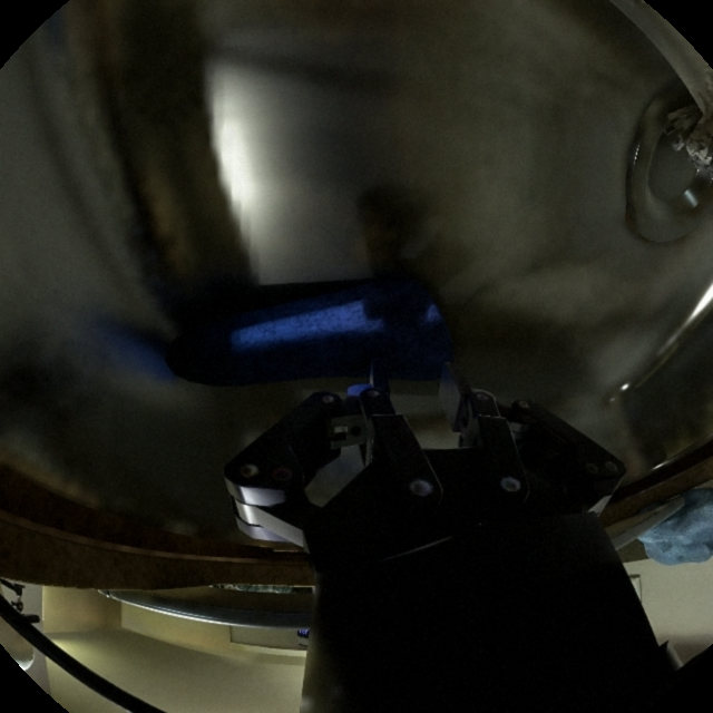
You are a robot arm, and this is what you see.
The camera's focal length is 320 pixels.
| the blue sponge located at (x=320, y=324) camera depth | 155 mm |
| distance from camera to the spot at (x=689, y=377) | 184 mm |
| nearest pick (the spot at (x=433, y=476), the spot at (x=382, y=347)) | the spot at (x=433, y=476) |
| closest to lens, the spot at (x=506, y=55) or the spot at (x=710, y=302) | the spot at (x=506, y=55) |
